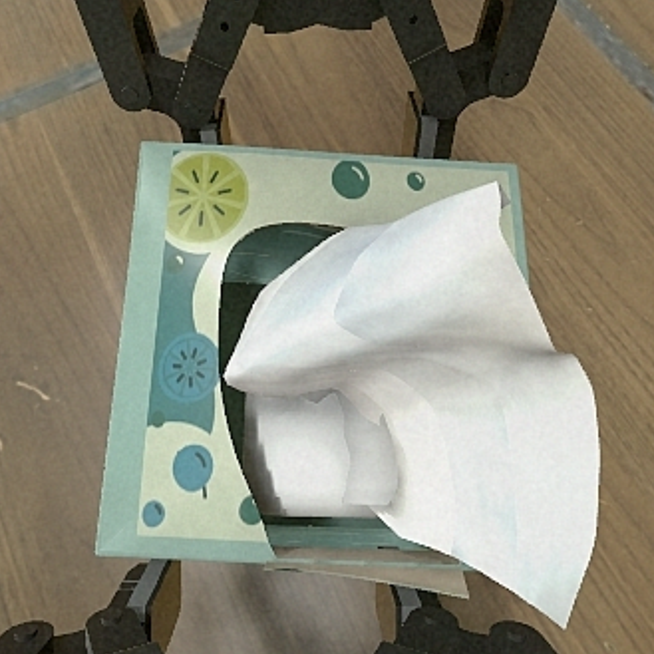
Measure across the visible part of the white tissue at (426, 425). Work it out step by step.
Actual size ≈ 8.9 cm
Opposite edges: (341, 231), (495, 580)
Size in pixels = √((495 - 341)² + (580 - 231)²) = 381 px
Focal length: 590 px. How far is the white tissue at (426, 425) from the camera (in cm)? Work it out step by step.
Distance = focal length × actual size / size in pixels = 590 × 8.9 / 381 = 13.8 cm
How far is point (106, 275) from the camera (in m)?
0.34
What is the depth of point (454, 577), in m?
0.13
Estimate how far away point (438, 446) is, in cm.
14.4
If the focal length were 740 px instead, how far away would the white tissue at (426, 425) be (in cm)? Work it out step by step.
Distance = focal length × actual size / size in pixels = 740 × 8.9 / 381 = 17.3 cm
